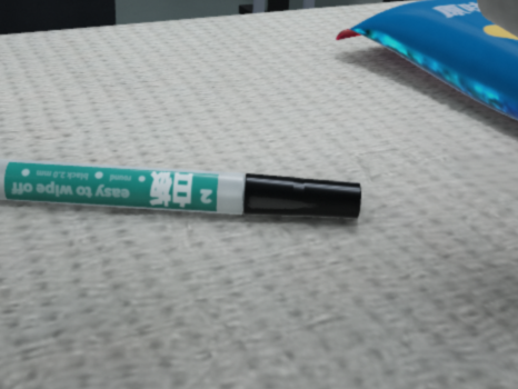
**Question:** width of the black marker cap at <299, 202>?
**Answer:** 1.5 cm

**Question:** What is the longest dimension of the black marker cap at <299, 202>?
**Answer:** 4.4 cm

